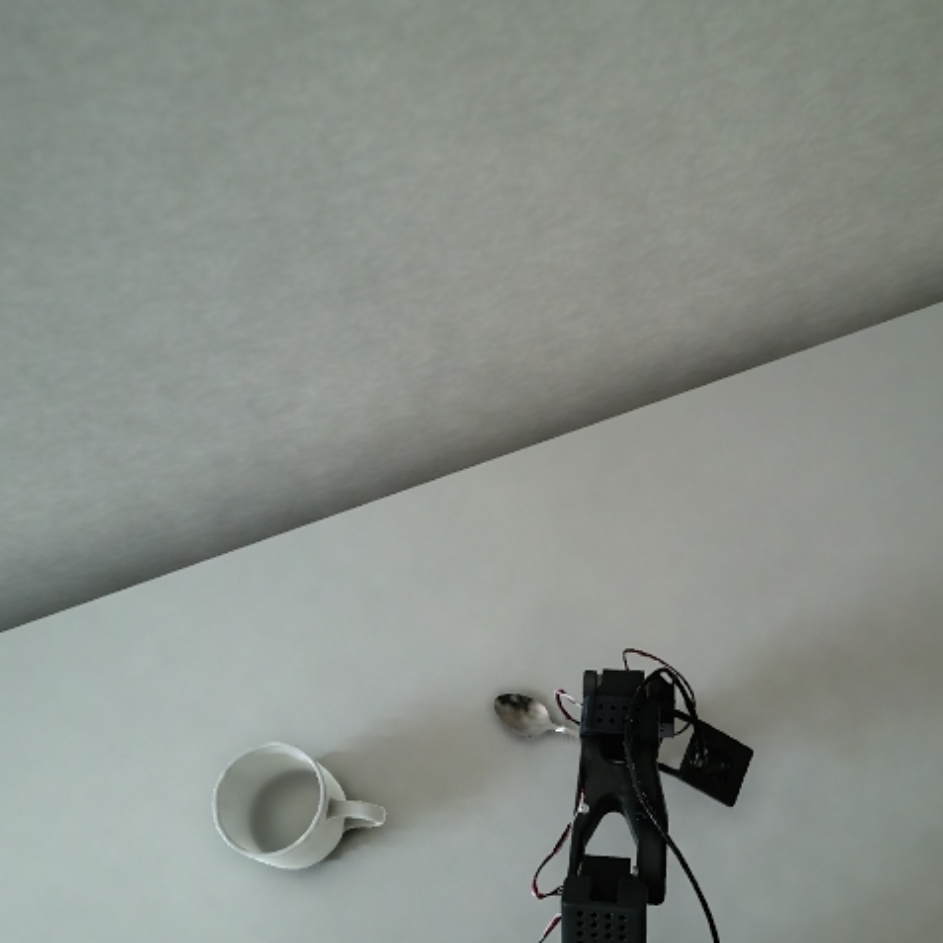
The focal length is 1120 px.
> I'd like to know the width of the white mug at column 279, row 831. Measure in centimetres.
11.0 centimeters.
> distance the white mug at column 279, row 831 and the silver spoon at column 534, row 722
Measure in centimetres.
22.4 centimeters.
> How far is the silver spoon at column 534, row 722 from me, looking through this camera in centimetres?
93.5 centimeters.
